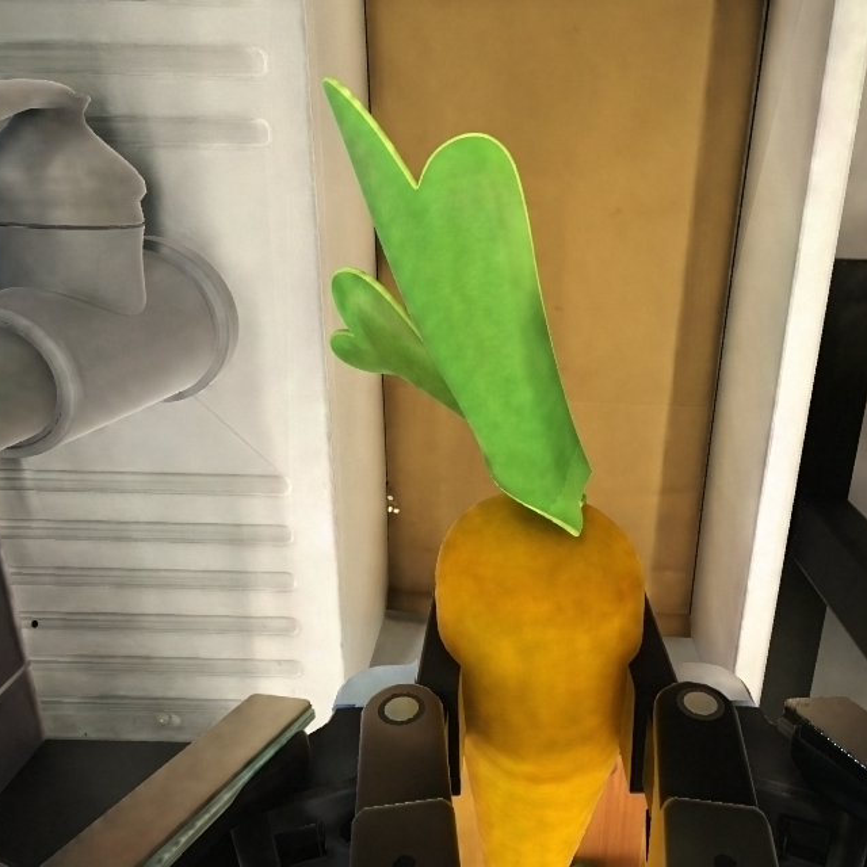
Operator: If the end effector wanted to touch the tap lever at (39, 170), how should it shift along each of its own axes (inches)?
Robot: Left 4.2 inches, up 3.5 inches, forward 1.3 inches
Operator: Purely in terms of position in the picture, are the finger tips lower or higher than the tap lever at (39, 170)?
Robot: Lower
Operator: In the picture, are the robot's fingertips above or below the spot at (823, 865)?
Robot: Above
